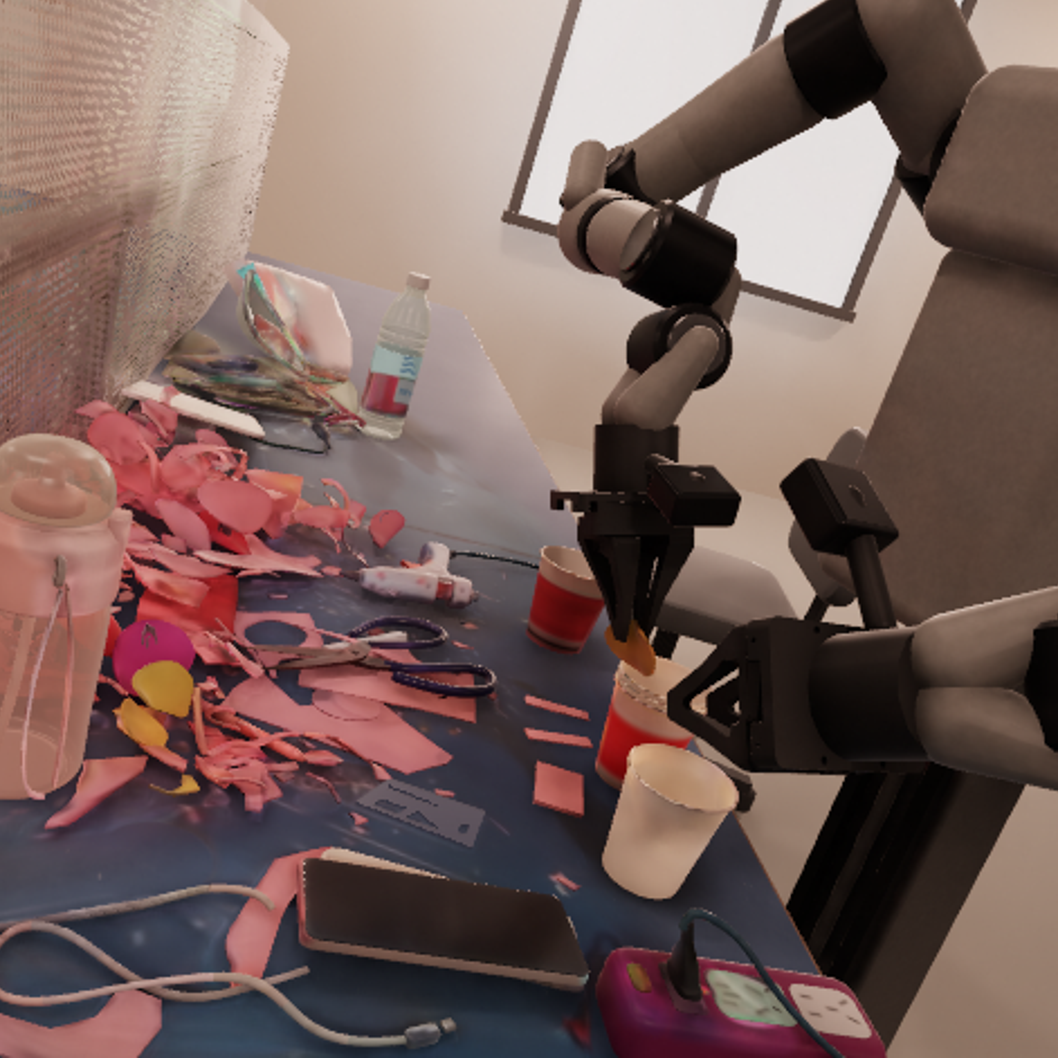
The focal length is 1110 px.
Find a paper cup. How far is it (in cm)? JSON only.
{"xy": [666, 850], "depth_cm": 68.4}
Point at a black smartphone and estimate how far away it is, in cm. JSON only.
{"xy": [349, 908], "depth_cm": 57.8}
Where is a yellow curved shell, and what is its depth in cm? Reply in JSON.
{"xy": [158, 690], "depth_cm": 69.3}
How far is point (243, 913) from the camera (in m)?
0.583
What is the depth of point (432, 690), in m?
0.857
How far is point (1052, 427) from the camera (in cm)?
76.5
